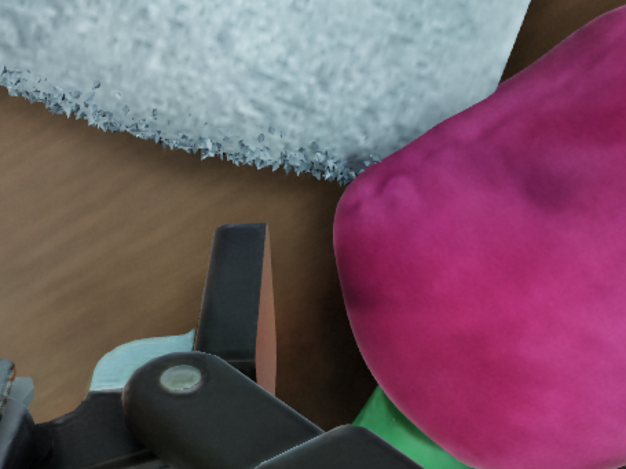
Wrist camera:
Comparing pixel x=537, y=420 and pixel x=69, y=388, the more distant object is pixel x=69, y=388.
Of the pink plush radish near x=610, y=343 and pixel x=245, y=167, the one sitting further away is pixel x=245, y=167.
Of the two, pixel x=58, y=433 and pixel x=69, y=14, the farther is pixel x=69, y=14.
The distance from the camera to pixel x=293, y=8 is 15 centimetres.
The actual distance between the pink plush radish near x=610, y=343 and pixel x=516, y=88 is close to 4 centimetres.
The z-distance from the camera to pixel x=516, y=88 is 15 centimetres.
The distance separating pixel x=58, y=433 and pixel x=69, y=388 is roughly 8 centimetres.
